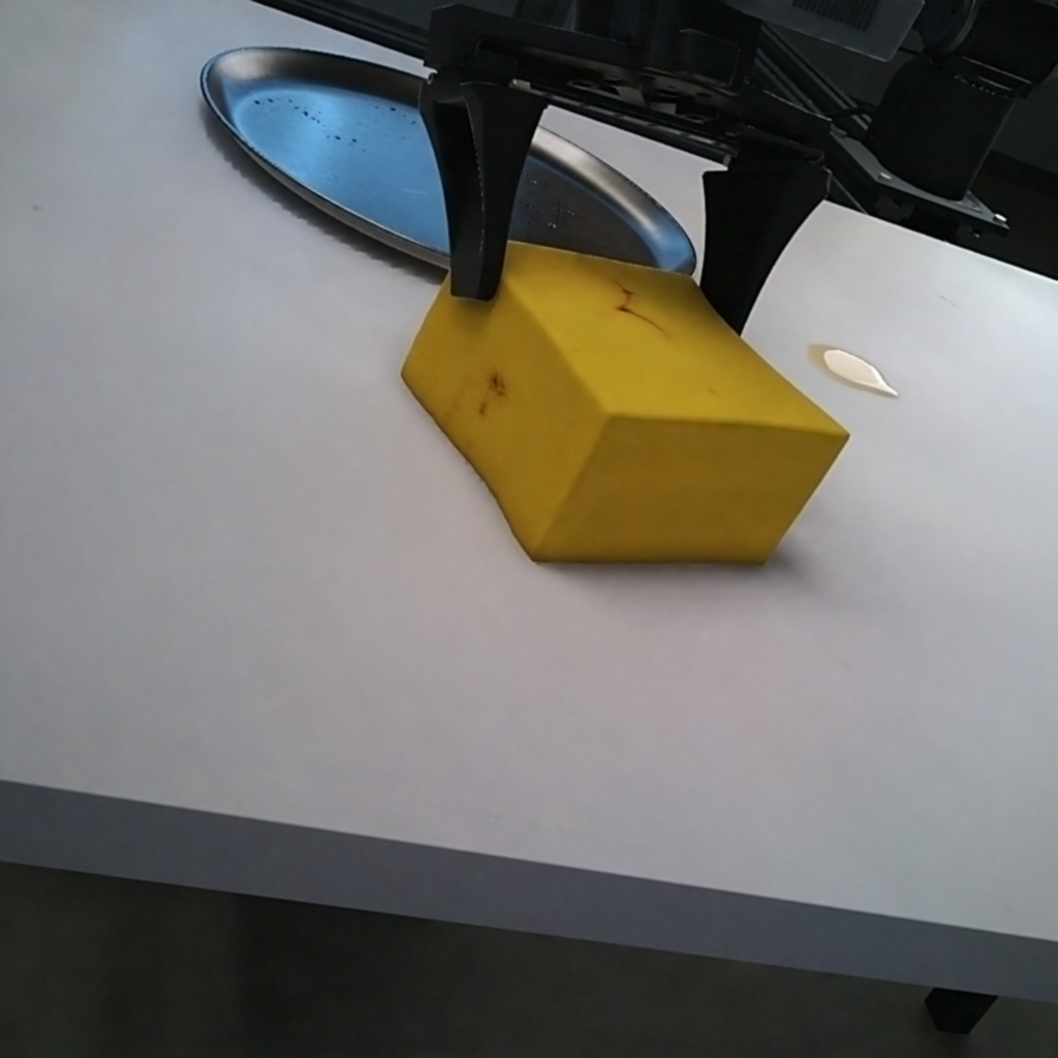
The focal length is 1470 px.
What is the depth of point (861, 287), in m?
0.897
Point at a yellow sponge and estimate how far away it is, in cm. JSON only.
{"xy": [652, 421], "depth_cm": 45.9}
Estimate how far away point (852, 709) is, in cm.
47.8
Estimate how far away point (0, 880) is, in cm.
123.1
